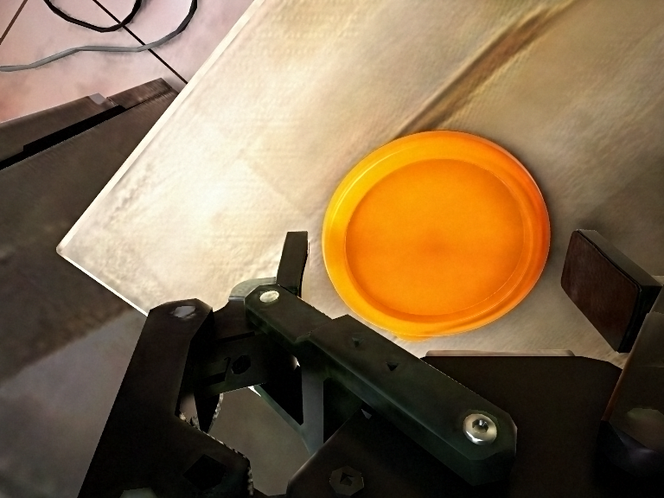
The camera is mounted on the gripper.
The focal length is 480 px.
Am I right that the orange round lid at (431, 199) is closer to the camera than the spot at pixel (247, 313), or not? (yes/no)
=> No
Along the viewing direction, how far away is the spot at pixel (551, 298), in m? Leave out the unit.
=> 0.185
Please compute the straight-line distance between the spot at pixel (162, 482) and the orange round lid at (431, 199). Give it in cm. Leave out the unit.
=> 12.4
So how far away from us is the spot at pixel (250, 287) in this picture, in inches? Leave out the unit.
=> 4.9
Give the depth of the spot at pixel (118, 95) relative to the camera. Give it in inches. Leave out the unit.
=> 31.4
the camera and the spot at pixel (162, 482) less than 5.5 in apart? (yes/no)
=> Yes
